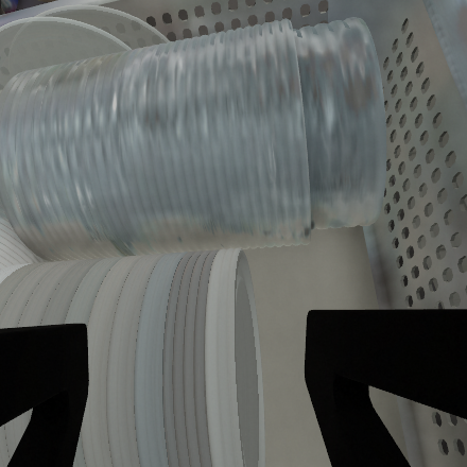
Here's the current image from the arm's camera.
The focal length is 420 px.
Q1. In the direction the gripper is pointing, how far off is the surface at (75, 92)? (Unit: cm) Roughly is fine. Digits only.
A1. 16

Q2. Along the tool's pointing axis, how far past the tip is the surface at (235, 103)? (Unit: cm) Roughly is fine. Digits only.
A2. 13

Q3. sideways offset the surface at (75, 92) vs gripper
(Unit: cm) Roughly is fine. Digits only. Positive means right.
A3. -6

Q4. To aim at the surface at (235, 103), where should the TCP go, across and up or down? (Unit: cm) Roughly is fine. Digits only. Use signs: + is right and up.
A4. 2, 6

